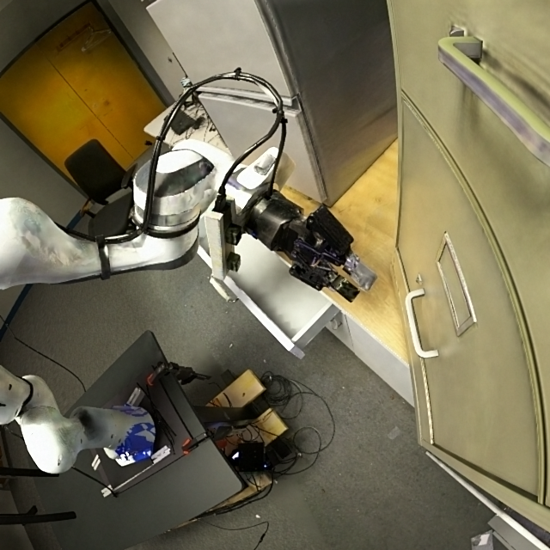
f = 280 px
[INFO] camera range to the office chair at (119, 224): 1.797 metres
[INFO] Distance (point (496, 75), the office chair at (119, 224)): 2.133 metres
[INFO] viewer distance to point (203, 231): 1.000 metres
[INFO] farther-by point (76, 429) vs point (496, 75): 0.355 metres
